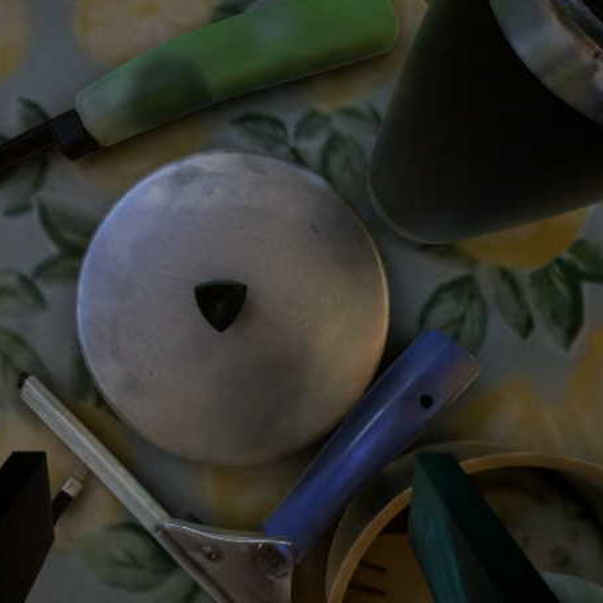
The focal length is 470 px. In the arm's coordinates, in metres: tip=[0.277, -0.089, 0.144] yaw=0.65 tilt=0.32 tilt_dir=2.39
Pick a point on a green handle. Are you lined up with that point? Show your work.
Green handle: pixel (256, 44)
Spot straight below the gripper: (252, 390)
Error right in the picture: about 0.003 m
Error up in the picture: about 0.172 m
Picture right, in the arm's axes = (cos(yaw), sin(yaw)) = (cos(0.65), sin(0.65)) = (0.796, 0.605)
Picture up, in the arm's axes = (-sin(yaw), cos(yaw)) = (-0.605, 0.796)
Move = error right * picture right + error up * picture up = 0.003 * (0.796, 0.605) + 0.172 * (-0.605, 0.796) = (-0.102, 0.139) m
New position = tip + move = (0.277, -0.089) + (-0.102, 0.139) = (0.175, 0.050) m
Length of the move = sqrt((-0.102)^2 + 0.139^2) = 0.172 m
Lined up (within 0.02 m)? 0.172 >= 0.02, so no
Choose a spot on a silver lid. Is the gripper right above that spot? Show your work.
Silver lid: pixel (251, 259)
Spot straight below the gripper: (252, 390)
Error right in the picture: about 0.000 m
Error up in the picture: about 0.063 m
Picture right, in the arm's axes = (cos(yaw), sin(yaw)) = (cos(0.65), sin(0.65)) = (0.796, 0.605)
Picture up, in the arm's axes = (-sin(yaw), cos(yaw)) = (-0.605, 0.796)
Move = error right * picture right + error up * picture up = 0.000 * (0.796, 0.605) + 0.063 * (-0.605, 0.796) = (-0.038, 0.050) m
New position = tip + move = (0.277, -0.089) + (-0.038, 0.050) = (0.239, -0.039) m
Length of the move = sqrt((-0.038)^2 + 0.050^2) = 0.063 m
Lined up (within 0.02 m)? 0.063 >= 0.02, so no
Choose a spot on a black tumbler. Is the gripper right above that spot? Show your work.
Black tumbler: pixel (568, 138)
Spot straight below the gripper: (252, 390)
Error right in the picture: about 0.073 m
Error up in the picture: about 0.073 m
Picture right, in the arm's axes = (cos(yaw), sin(yaw)) = (cos(0.65), sin(0.65)) = (0.796, 0.605)
Picture up, in the arm's axes = (-sin(yaw), cos(yaw)) = (-0.605, 0.796)
Move = error right * picture right + error up * picture up = 0.073 * (0.796, 0.605) + 0.073 * (-0.605, 0.796) = (0.014, 0.102) m
New position = tip + move = (0.277, -0.089) + (0.014, 0.102) = (0.291, 0.013) m
Length of the move = sqrt(0.014^2 + 0.102^2) = 0.103 m
Lined up (within 0.02 m)? 0.103 >= 0.02, so no
